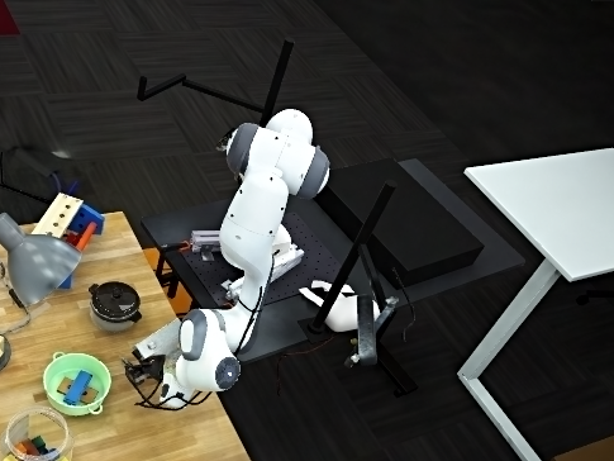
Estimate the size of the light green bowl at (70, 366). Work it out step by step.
True span ≈ 15.4 cm
Opposite edges: (43, 382), (109, 386)
Span in pixels = √((109 - 43)² + (386 - 382)²) = 66 px
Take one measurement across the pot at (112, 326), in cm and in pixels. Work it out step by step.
True span ≈ 10.8 cm
Opposite edges: (91, 314), (132, 323)
Span in pixels = √((132 - 91)² + (323 - 314)²) = 42 px
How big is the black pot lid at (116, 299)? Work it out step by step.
True span ≈ 12.4 cm
Opposite edges: (91, 299), (140, 299)
Span in pixels = 140 - 91 = 49 px
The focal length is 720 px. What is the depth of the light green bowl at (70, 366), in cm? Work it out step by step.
Depth = focal length × true span / span in pixels = 720 × 15.4 / 66 = 168.0 cm
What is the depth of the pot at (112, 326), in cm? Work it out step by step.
Depth = focal length × true span / span in pixels = 720 × 10.8 / 42 = 185.1 cm
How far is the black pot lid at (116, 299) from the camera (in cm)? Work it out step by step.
Depth = focal length × true span / span in pixels = 720 × 12.4 / 49 = 182.2 cm
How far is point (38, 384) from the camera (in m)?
1.703
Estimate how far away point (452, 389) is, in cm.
300.8
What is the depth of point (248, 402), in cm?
274.5
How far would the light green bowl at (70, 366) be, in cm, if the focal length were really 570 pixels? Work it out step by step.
Depth = focal length × true span / span in pixels = 570 × 15.4 / 66 = 133.0 cm
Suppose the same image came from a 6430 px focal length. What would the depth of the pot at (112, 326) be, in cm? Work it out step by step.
Depth = focal length × true span / span in pixels = 6430 × 10.8 / 42 = 1653.4 cm
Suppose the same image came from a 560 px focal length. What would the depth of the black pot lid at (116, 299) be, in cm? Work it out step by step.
Depth = focal length × true span / span in pixels = 560 × 12.4 / 49 = 141.7 cm
